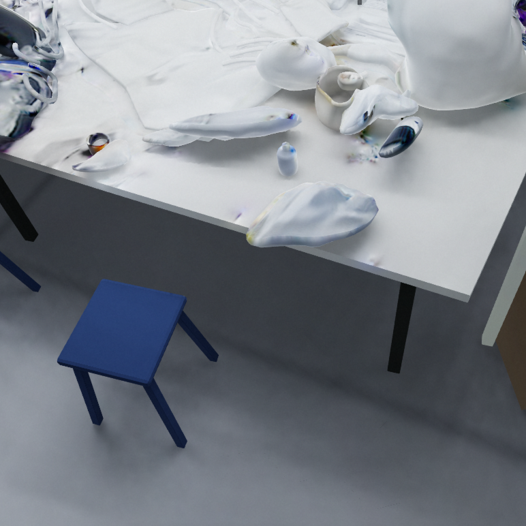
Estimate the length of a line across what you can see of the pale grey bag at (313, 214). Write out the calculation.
Actual span ~ 34.3 cm
Opposite edges: (253, 221), (377, 207)
Apparent span = sqrt((377 - 253)**2 + (221 - 207)**2) = 125 px
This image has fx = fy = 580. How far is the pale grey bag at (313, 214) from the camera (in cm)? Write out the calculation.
Depth = focal length * actual span / apparent span = 580 * 34.3 / 125 = 159.2 cm
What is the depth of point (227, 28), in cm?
222.2
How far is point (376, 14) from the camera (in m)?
2.27
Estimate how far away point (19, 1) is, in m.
2.48
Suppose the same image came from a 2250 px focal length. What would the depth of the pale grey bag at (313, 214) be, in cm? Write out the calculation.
Depth = focal length * actual span / apparent span = 2250 * 34.3 / 125 = 617.4 cm
